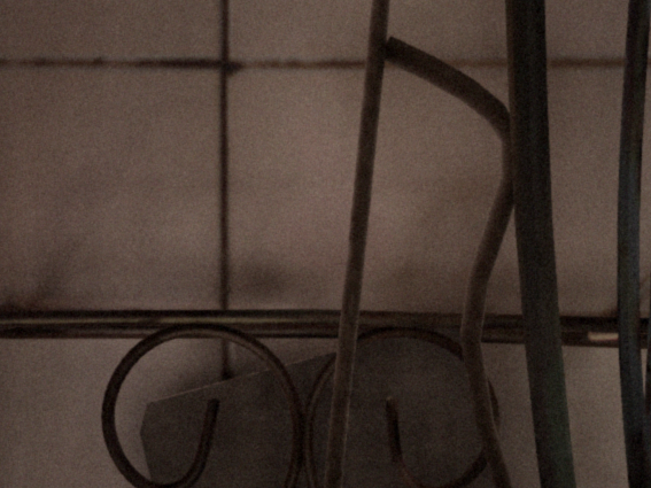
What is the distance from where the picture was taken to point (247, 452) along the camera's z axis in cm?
21.2

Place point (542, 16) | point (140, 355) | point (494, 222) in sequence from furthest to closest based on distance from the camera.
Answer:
point (140, 355), point (494, 222), point (542, 16)

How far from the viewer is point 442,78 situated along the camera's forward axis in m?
0.112

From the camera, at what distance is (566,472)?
0.087m

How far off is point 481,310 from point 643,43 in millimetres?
61

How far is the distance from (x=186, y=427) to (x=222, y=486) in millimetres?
17

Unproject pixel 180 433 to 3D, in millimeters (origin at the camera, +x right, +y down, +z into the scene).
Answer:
(-36, 47, 211)

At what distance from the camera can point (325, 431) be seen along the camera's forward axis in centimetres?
21.2

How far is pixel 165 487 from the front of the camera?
0.171 metres

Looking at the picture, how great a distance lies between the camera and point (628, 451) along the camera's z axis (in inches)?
5.49

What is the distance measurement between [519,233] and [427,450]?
0.458ft

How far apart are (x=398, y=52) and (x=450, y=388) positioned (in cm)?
12.0

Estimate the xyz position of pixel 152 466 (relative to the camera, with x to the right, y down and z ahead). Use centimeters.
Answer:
(-4.3, 5.5, 21.1)

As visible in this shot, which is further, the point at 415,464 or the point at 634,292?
the point at 415,464

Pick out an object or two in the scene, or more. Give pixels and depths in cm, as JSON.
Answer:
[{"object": "wire wall rack", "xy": [294, 326], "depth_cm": 22.8}, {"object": "dark power cord", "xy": [629, 207], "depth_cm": 14.3}]

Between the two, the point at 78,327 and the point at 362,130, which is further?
the point at 78,327

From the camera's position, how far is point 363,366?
0.212 meters

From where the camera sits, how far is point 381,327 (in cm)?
17.4
